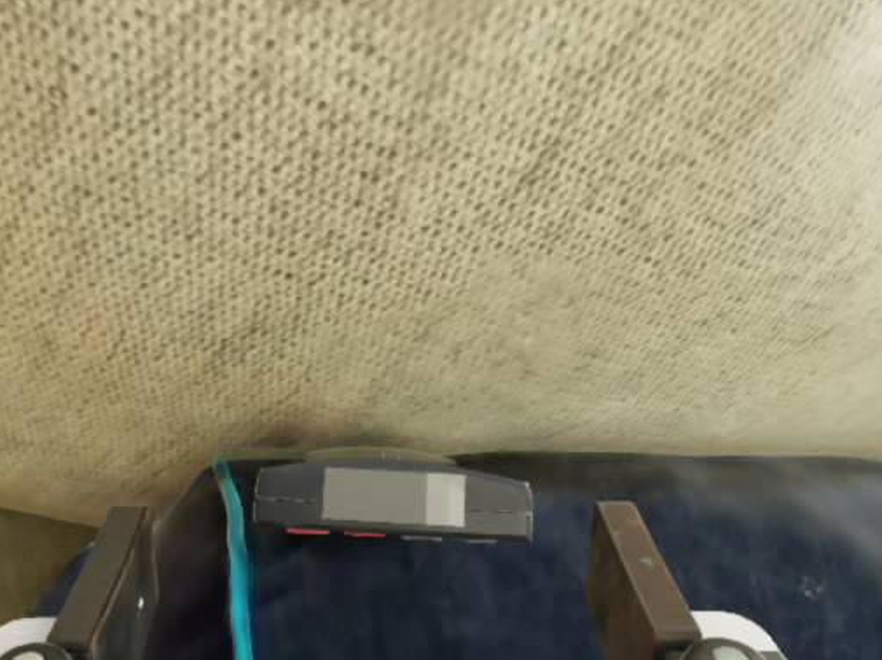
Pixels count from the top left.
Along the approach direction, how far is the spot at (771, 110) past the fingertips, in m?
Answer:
~0.043 m
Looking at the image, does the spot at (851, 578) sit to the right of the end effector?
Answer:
yes
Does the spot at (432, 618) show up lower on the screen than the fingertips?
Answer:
yes
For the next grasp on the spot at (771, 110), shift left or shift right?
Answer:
right
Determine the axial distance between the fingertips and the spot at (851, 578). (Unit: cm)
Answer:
~7.0 cm
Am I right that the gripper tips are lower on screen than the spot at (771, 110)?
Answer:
yes
